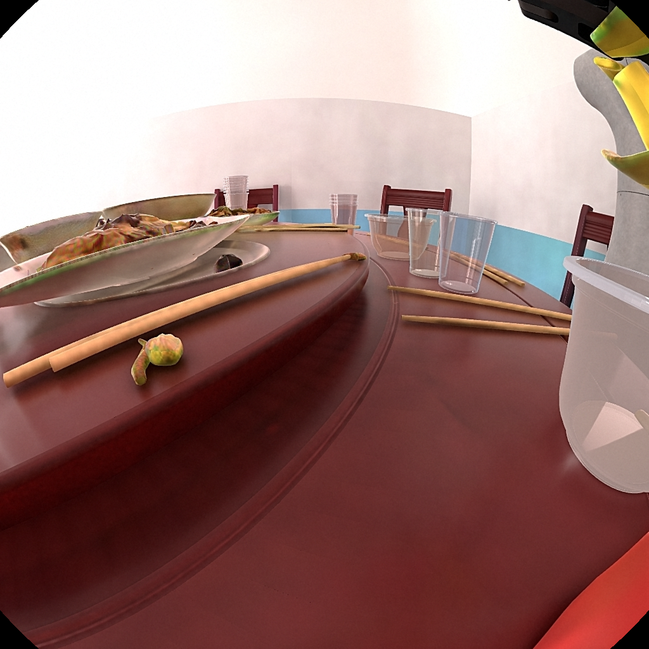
Tell me the distance from the viewpoint to the chopstick at (163, 316). 12.2 centimeters
What is the Euclidean distance between the clear cup at (472, 243) and the chopstick at (163, 316)? 27.6 centimeters
which of point (479, 516) and the clear cup at (472, 243) does the camera see from farther away The clear cup at (472, 243)
Can you estimate how far the food scrap at (139, 366) is from point (251, 616)? 8.4 centimeters
